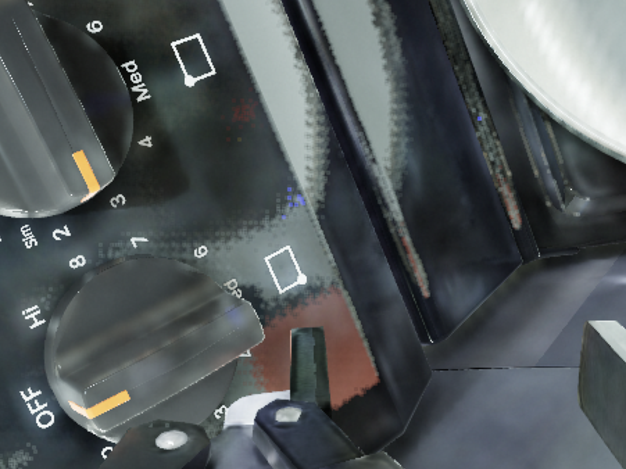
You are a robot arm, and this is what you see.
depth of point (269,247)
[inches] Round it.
Its depth is about 9 in.
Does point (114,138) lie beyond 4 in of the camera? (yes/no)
yes
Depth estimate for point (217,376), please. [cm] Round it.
Roughly 21 cm.
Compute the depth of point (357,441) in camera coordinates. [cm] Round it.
About 25 cm from the camera.
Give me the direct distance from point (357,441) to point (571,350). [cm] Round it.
The distance is about 9 cm.
